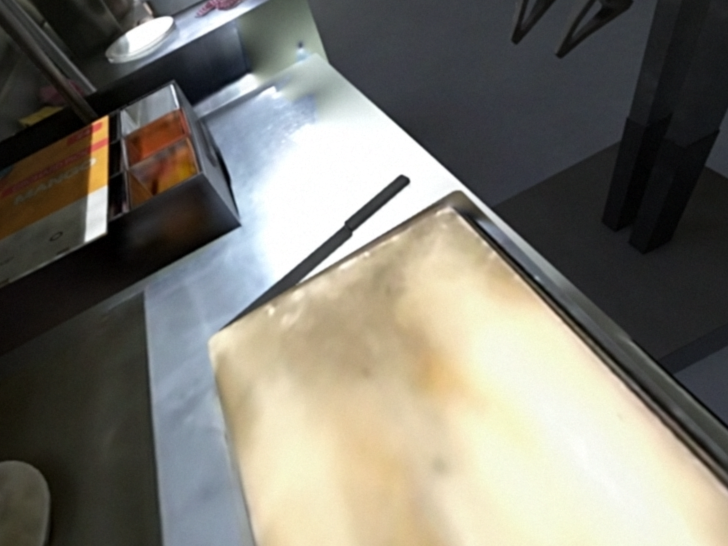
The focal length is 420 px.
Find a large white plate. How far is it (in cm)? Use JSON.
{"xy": [132, 38], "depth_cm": 130.9}
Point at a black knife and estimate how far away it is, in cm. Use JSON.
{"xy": [348, 231], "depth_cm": 52.9}
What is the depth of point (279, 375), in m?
0.392
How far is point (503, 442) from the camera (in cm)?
30.3
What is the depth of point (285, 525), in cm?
31.4
